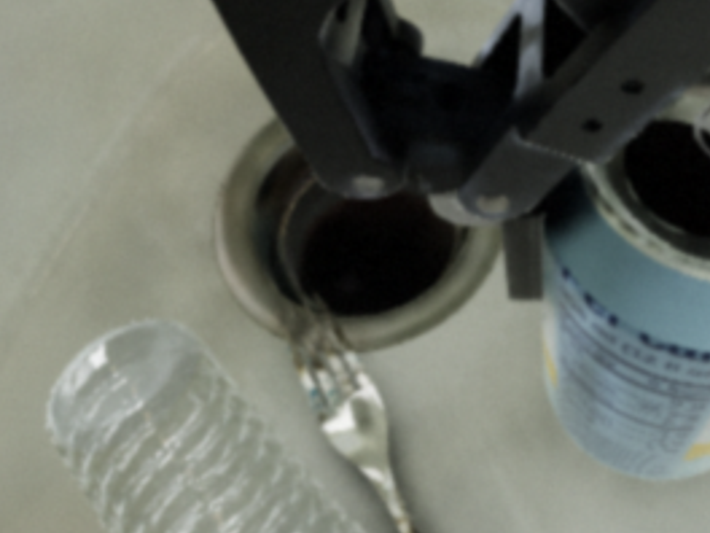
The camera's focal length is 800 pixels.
Q: From the camera, how far is point (574, 426) (inches)?
A: It's roughly 7.8 in from the lens.
Q: What's the distance to the fork at (340, 423) from the camera position (inches)?
A: It's roughly 10.4 in from the lens.
Q: Compute the depth of point (445, 17) in camera coordinates. Report lengths in inches.
A: It's about 12.6 in away.
